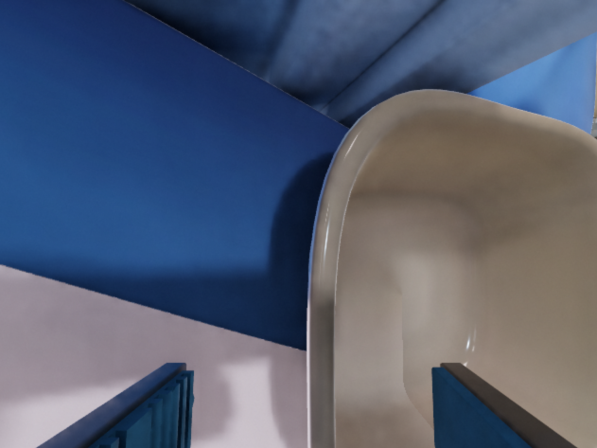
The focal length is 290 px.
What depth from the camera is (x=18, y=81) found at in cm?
12.8

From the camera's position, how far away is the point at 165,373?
78 mm

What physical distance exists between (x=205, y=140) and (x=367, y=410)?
7.32 inches

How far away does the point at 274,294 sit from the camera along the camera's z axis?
168 mm

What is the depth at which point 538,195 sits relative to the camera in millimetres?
179

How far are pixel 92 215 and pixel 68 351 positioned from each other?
6.0 centimetres

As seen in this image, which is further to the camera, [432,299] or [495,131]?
[432,299]

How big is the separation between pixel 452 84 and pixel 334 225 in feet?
0.320

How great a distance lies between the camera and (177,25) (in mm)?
162

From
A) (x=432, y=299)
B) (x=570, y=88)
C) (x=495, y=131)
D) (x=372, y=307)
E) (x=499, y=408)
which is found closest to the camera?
(x=499, y=408)

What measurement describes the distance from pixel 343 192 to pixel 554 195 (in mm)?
177

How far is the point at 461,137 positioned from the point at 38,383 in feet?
0.700

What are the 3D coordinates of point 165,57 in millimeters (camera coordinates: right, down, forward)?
(-63, -80, 147)

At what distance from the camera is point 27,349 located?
0.129 m

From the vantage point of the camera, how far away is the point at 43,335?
13.1cm

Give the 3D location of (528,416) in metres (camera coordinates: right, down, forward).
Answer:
(0.044, 0.036, 0.051)

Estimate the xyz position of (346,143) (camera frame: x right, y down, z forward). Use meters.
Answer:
(0.015, -0.024, 0.086)

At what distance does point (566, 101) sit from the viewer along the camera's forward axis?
26.9 centimetres

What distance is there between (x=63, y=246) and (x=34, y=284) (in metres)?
0.018

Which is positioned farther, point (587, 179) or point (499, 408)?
point (587, 179)

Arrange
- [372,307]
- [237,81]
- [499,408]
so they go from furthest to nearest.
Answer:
[372,307] → [237,81] → [499,408]

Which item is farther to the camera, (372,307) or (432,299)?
(432,299)

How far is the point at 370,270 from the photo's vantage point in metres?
0.187
